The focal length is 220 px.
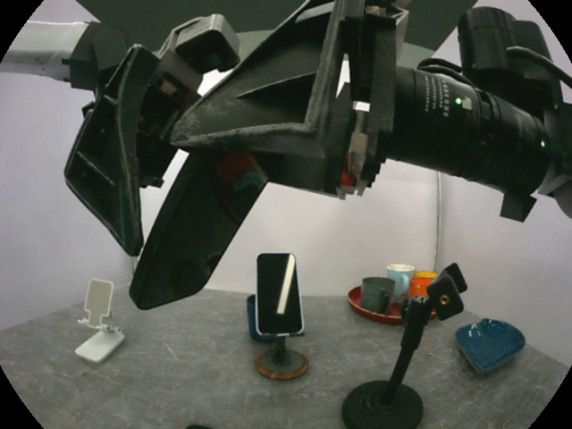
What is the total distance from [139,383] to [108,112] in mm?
355

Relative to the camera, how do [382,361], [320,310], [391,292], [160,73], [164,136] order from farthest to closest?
[320,310] > [391,292] > [382,361] > [164,136] > [160,73]

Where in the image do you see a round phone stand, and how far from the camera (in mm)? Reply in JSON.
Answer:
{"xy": [270, 361], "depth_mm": 321}

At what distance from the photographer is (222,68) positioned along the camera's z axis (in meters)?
0.167

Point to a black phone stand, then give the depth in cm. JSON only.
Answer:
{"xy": [395, 402], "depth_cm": 18.5}

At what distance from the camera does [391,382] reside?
7.46 inches

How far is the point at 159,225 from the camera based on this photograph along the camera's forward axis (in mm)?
101

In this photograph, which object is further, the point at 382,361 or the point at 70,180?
the point at 382,361

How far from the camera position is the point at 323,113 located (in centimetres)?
6.1

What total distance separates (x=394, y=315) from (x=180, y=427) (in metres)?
0.527

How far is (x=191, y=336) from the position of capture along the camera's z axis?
392 mm

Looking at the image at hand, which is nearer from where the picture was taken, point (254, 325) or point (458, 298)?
point (458, 298)

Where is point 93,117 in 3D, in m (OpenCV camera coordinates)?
(-0.117, -0.059, 0.091)

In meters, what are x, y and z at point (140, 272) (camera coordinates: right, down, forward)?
(-0.082, 0.032, 0.104)

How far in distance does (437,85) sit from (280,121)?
0.265 ft

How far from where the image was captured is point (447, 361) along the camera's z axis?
0.871 feet

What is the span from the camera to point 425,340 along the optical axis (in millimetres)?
353

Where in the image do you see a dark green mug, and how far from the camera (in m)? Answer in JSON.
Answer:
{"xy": [372, 293], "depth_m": 0.504}

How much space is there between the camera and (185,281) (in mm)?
143

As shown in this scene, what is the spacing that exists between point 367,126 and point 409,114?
28 mm

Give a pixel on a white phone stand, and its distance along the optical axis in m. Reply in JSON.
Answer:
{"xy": [103, 341], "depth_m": 0.274}
